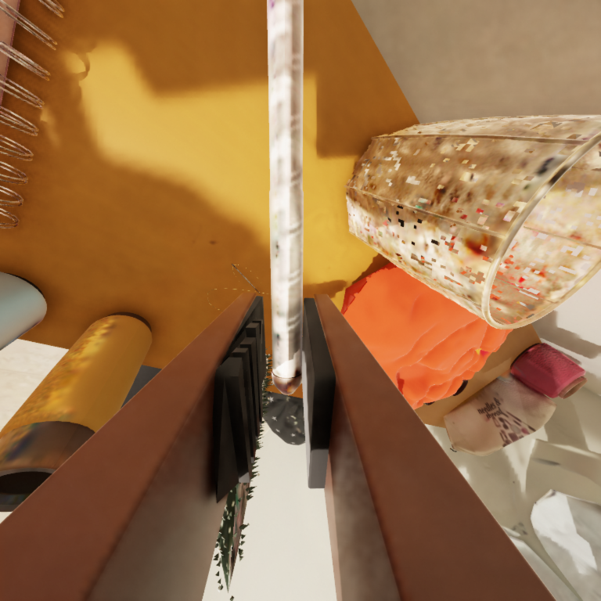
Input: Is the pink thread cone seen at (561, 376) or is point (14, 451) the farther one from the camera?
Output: pink thread cone seen at (561, 376)
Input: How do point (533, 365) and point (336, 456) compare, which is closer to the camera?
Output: point (336, 456)
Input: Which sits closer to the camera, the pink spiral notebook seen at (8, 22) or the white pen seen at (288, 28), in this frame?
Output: white pen
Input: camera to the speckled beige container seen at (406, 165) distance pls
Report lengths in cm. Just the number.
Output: 11.7
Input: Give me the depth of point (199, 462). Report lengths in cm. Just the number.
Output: 2.5
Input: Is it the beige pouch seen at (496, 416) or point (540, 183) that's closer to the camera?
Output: point (540, 183)
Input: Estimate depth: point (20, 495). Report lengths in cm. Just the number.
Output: 8.4
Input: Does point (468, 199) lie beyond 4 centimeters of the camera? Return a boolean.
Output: True
